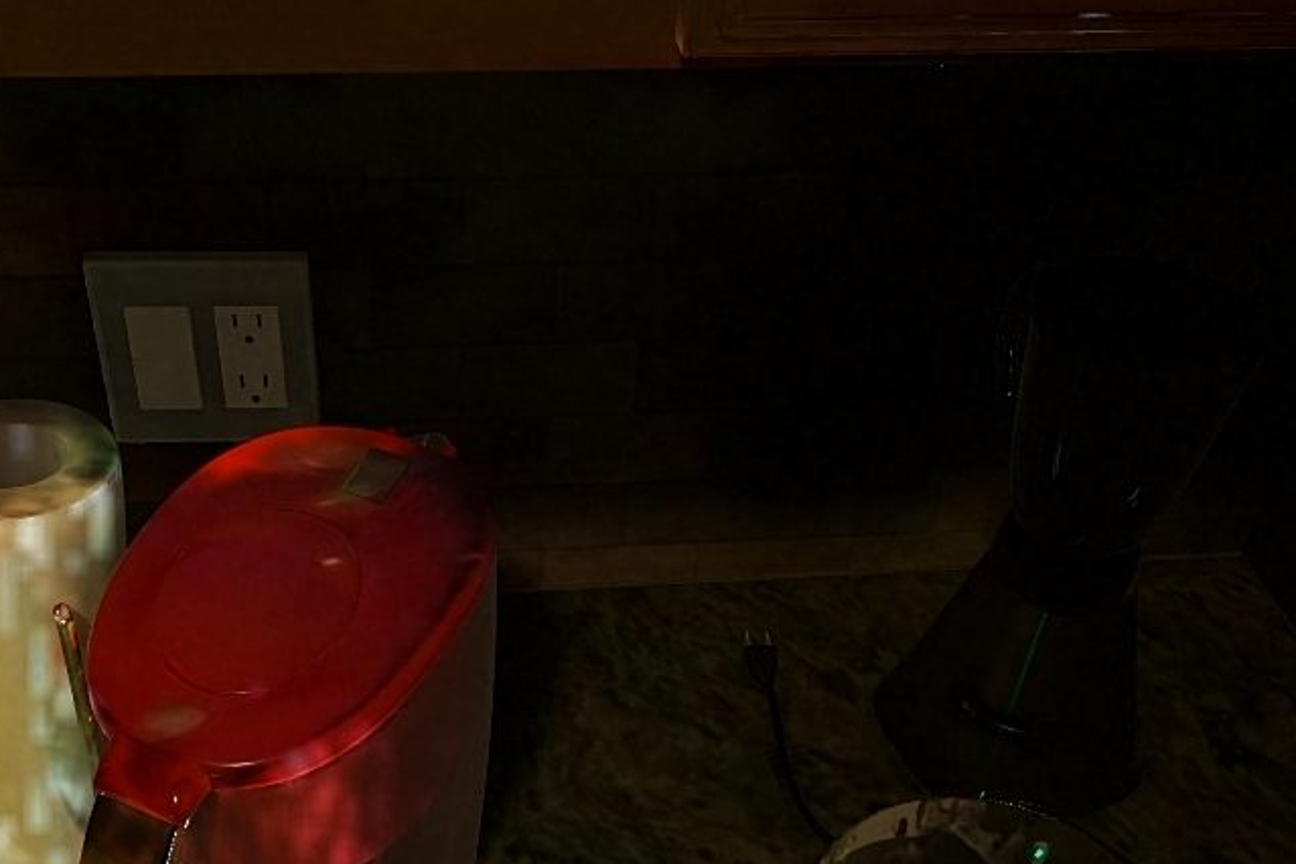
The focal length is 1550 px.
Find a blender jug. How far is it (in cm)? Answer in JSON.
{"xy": [1102, 412], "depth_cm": 71.3}
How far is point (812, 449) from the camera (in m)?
0.947
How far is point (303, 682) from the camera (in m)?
0.562
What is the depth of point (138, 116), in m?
0.763
